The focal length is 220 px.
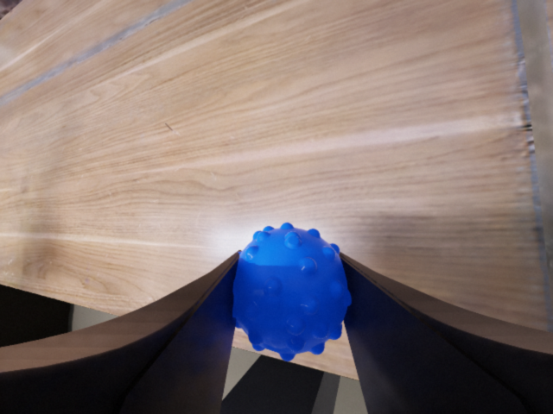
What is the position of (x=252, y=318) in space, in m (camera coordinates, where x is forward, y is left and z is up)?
(0.084, 0.009, -0.044)

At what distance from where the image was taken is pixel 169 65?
325mm

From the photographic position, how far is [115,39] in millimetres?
389

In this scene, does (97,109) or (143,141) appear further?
(97,109)

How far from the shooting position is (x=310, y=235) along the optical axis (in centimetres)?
10.2

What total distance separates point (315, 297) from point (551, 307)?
7.50 inches

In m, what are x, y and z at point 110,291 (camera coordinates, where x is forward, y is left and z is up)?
(0.336, 0.258, -0.131)

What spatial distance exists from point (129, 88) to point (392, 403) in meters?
0.481

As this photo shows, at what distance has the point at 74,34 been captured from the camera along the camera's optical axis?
1.475 feet

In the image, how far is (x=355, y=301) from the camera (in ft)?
0.285

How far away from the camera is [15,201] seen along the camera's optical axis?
49.4cm

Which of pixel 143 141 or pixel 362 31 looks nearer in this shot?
pixel 362 31

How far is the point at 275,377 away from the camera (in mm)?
408

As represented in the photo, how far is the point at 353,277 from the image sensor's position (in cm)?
8.8

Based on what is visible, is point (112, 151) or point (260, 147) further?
point (112, 151)

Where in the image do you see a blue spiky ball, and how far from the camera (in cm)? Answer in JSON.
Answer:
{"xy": [284, 264], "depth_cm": 8.7}

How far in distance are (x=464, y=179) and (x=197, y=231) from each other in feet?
0.913

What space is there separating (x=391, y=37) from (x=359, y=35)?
0.100 ft
